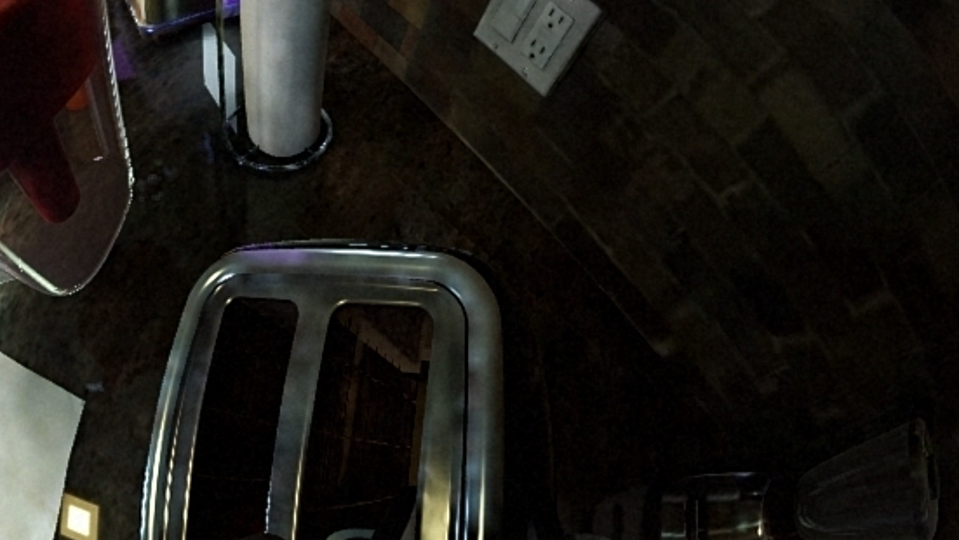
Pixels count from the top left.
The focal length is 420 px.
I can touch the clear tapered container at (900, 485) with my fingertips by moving thirty centimetres right, seven centimetres down and five centimetres forward.
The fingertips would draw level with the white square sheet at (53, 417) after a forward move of eight centimetres.
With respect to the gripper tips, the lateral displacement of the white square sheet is thirty-five centimetres left.
